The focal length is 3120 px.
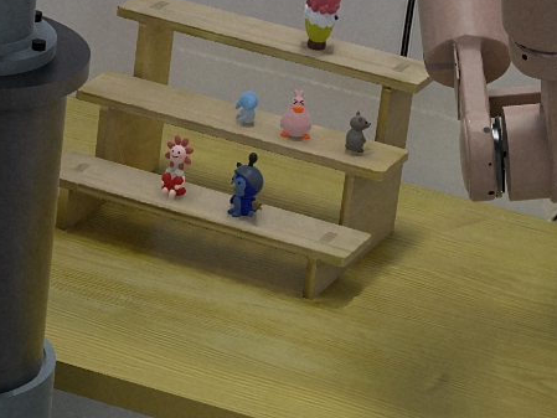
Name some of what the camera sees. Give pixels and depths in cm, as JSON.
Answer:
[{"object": "blue figurine", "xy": [245, 191], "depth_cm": 267.1}, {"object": "small pink duck figurine", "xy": [300, 120], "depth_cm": 270.8}, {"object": "grey figurine", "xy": [357, 122], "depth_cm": 268.9}]

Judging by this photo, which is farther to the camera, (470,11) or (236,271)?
(236,271)

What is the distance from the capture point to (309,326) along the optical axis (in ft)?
8.56

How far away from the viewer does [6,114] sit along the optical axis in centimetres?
218.4

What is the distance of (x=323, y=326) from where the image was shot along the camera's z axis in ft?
8.57

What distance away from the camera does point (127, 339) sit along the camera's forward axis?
100.23 inches

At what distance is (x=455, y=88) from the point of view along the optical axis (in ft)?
7.62

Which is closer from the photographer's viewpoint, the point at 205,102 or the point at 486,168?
the point at 486,168

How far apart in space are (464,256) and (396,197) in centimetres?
8.2

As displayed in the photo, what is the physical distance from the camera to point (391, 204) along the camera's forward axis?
2798mm

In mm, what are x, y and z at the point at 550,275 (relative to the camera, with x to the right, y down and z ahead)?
(241, 59, 2768)

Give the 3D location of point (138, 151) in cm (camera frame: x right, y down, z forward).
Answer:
(-12.8, -5.2, 284.6)

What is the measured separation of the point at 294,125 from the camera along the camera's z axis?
2.71 meters

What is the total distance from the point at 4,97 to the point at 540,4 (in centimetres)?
37.5

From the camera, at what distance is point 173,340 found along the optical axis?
255.4 cm

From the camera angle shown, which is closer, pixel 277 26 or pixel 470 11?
pixel 470 11

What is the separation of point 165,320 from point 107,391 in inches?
4.86

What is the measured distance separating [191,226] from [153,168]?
0.423 feet
